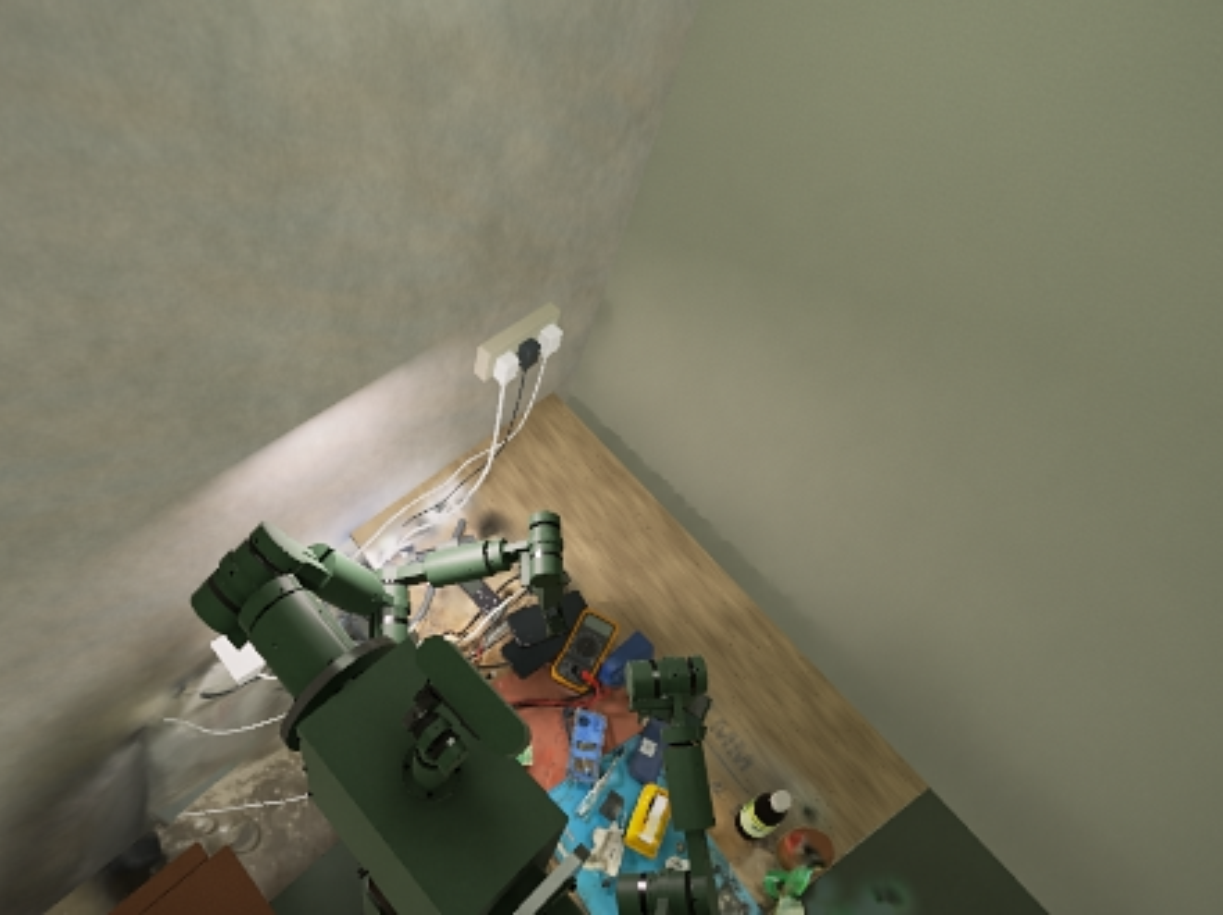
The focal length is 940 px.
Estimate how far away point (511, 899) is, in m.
1.088
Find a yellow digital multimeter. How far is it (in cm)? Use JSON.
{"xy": [597, 636], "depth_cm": 180.7}
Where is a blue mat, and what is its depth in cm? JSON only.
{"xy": [572, 797], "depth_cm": 167.2}
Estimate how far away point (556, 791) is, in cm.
167.5
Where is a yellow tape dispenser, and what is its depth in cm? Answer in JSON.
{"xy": [655, 813], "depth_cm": 161.5}
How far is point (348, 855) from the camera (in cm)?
206.4
